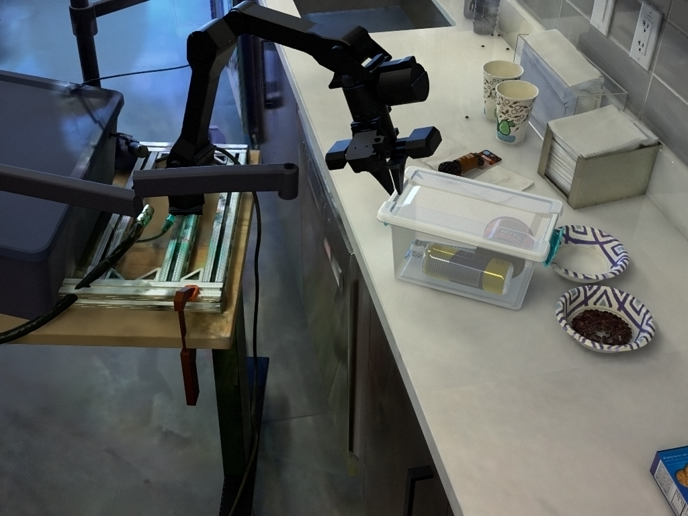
camera to the patterned bowl at (646,325) distance pls
A. 2.35 meters
B. 1.26 meters
B.
What depth would a depth sensor at the camera report for the paper cup at (522,97)?
A. 2.85 meters
B. 1.05 meters
C. 0.64 meters
D. 1.73 meters
D.
Depth comparison between the grey square napkin holder at (596,187) and the spot at pixel (678,479): which is farther?
A. the spot at pixel (678,479)
B. the grey square napkin holder at (596,187)
B.
What's the camera depth reading for the spot at pixel (84,27)?
A. 1.09 meters
B. 1.65 meters
B.
What depth does the camera see the spot at pixel (533,390) at?
A. 1.19 meters
B. 0.55 meters
C. 0.26 meters
A.
How much distance lies between the grey square napkin holder at (596,187) and the paper cup at (522,97), point to point?
A. 2.90 meters
B. 0.65 meters
C. 1.37 meters
D. 0.30 meters
D.
Let me check the distance from the patterned bowl at (646,325) to the spot at pixel (193,391).
A. 1.66 meters
B. 0.76 meters
B.
What's the camera depth reading for the spot at pixel (654,480)?
A. 1.07 meters
B. 2.21 meters
A.
